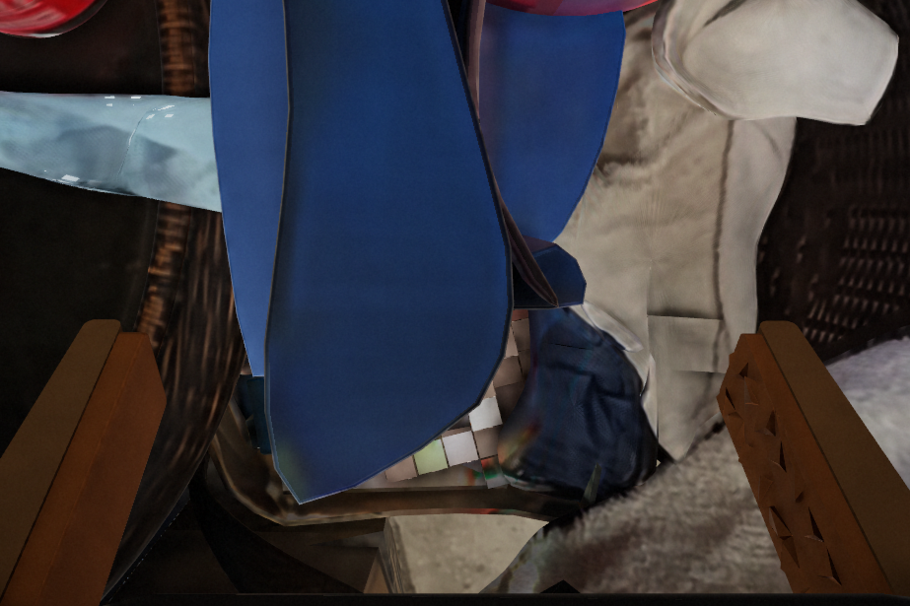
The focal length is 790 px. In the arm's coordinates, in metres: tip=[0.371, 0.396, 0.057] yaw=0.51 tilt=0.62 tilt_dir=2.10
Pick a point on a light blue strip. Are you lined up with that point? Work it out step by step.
Light blue strip: pixel (90, 154)
Going straight down, the gripper lands at: (436, 315)
Error right in the image: about -0.178 m
Error up in the image: about 0.058 m
Image right, in the arm's axes = (cos(yaw), sin(yaw)) = (cos(0.51), sin(0.51)) = (0.873, 0.488)
Image up, in the arm's axes = (-sin(yaw), cos(yaw)) = (-0.488, 0.873)
Move = error right * image right + error up * image up = -0.178 * (0.873, 0.488) + 0.058 * (-0.488, 0.873) = (-0.184, -0.036) m
Target = tip + move = (0.371, 0.396) + (-0.184, -0.036) = (0.187, 0.360) m
Distance to move = sqrt((-0.184)^2 + (-0.036)^2) = 0.187 m
Lined up (within 0.02 m)? 0.187 >= 0.02, so no
